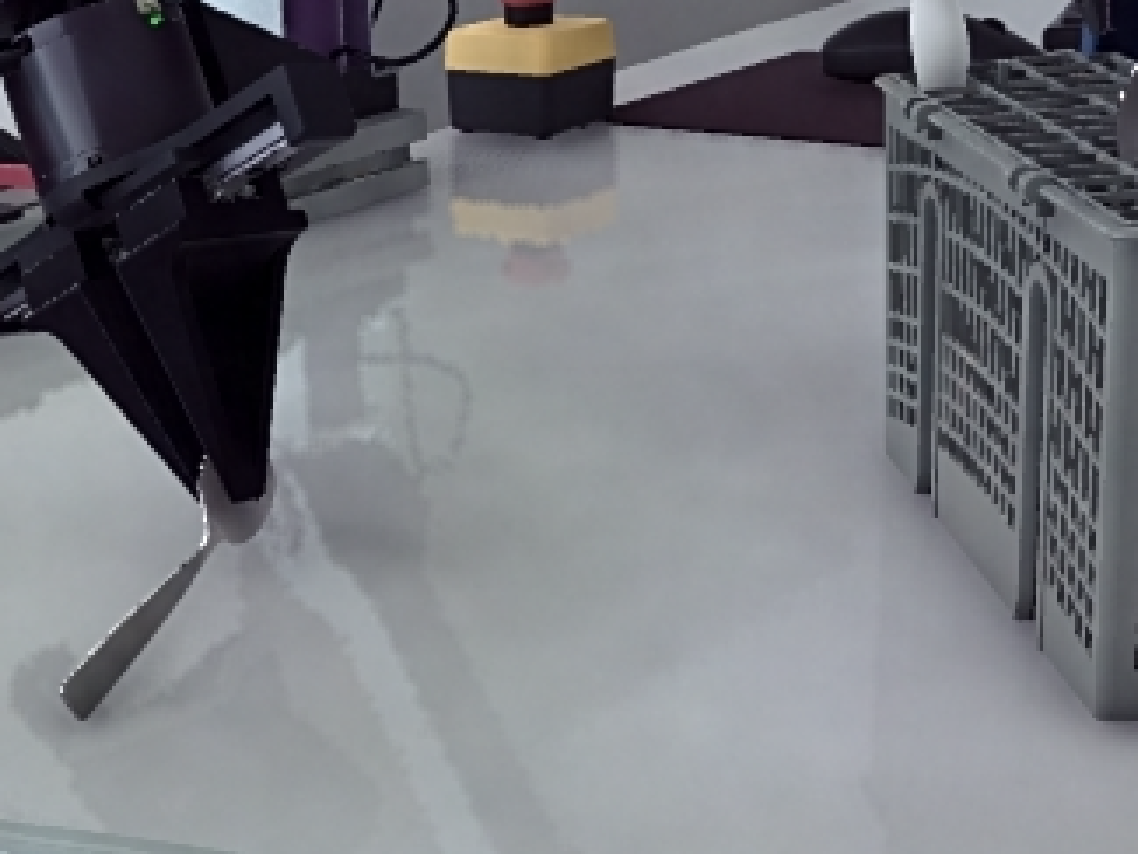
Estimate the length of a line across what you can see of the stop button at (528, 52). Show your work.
Physical size ~ 9.6 cm
Edges: (444, 52), (616, 52)
Size in pixels = 616 - 444 = 172 px
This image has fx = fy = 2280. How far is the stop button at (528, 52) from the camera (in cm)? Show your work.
Distance from the camera = focal length * physical size / size in pixels = 2280 * 9.6 / 172 = 127.3 cm
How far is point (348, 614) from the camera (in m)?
0.632
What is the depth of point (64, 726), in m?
0.574
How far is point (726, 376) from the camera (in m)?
0.820
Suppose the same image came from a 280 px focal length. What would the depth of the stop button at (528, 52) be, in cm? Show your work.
Distance from the camera = focal length * physical size / size in pixels = 280 * 9.6 / 172 = 15.6 cm
